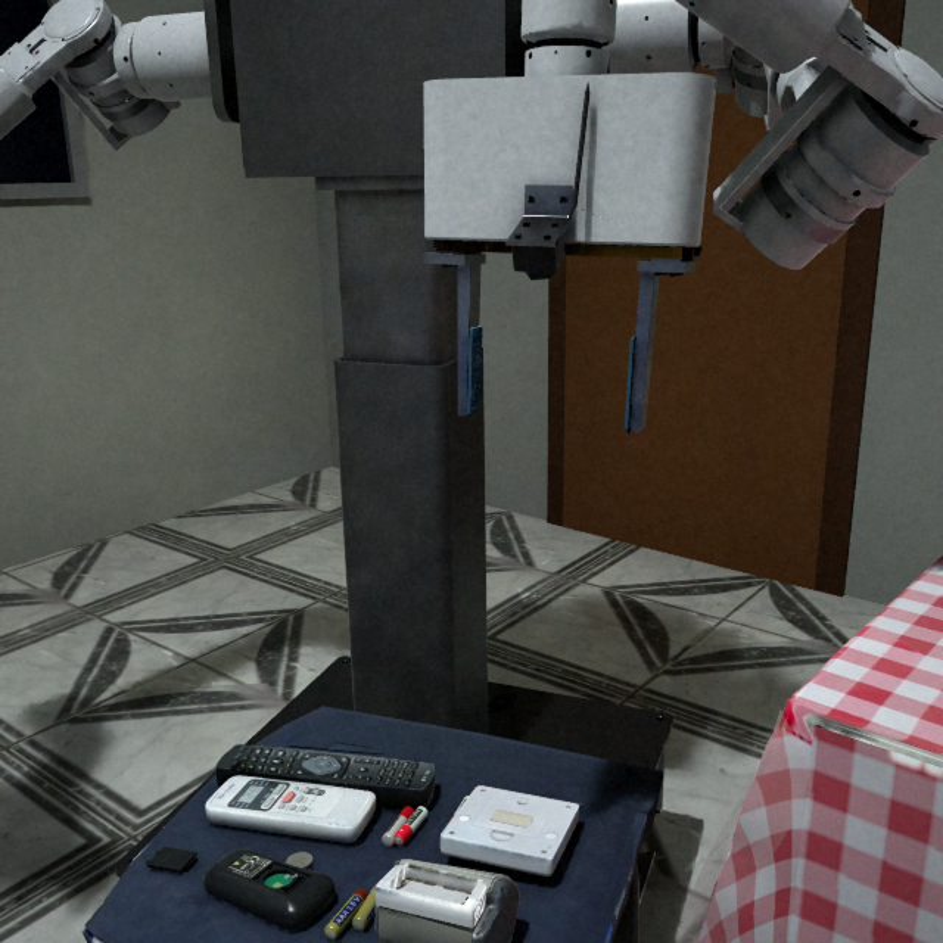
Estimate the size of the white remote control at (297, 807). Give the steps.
Physical size ~ 13.1 cm
Edges: (212, 796), (371, 818)
Apparent size = sqrt((371 - 212)**2 + (818 - 796)**2) = 161 px
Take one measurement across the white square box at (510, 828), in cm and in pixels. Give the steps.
Physical size ~ 8.7 cm
Edges: (453, 817), (568, 841)
Apparent size = sqrt((568 - 453)**2 + (841 - 817)**2) = 117 px
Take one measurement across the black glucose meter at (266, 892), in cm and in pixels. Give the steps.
Physical size ~ 4.3 cm
Edges: (258, 917), (277, 860)
Apparent size = sqrt((277 - 258)**2 + (917 - 860)**2) = 60 px
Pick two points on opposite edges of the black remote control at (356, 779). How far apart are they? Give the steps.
Physical size ~ 18.9 cm
Edges: (216, 764), (434, 788)
Apparent size = sqrt((434 - 216)**2 + (788 - 764)**2) = 219 px
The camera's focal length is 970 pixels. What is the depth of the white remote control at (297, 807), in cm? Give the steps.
Distance from the camera = focal length * physical size / apparent size = 970 * 13.1 / 161 = 78.9 cm
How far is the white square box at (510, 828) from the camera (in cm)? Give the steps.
Distance from the camera = focal length * physical size / apparent size = 970 * 8.7 / 117 = 72.1 cm
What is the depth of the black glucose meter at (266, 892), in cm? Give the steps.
Distance from the camera = focal length * physical size / apparent size = 970 * 4.3 / 60 = 69.5 cm
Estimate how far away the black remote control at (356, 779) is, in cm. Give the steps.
Distance from the camera = focal length * physical size / apparent size = 970 * 18.9 / 219 = 83.7 cm
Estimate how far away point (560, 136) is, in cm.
52.8
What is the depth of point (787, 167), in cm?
65.5
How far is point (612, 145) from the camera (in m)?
0.520
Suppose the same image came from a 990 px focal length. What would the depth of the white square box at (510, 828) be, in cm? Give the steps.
Distance from the camera = focal length * physical size / apparent size = 990 * 8.7 / 117 = 73.6 cm
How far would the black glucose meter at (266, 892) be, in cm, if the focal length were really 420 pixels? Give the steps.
Distance from the camera = focal length * physical size / apparent size = 420 * 4.3 / 60 = 30.1 cm
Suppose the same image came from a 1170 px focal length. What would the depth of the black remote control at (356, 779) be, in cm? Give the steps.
Distance from the camera = focal length * physical size / apparent size = 1170 * 18.9 / 219 = 101.0 cm
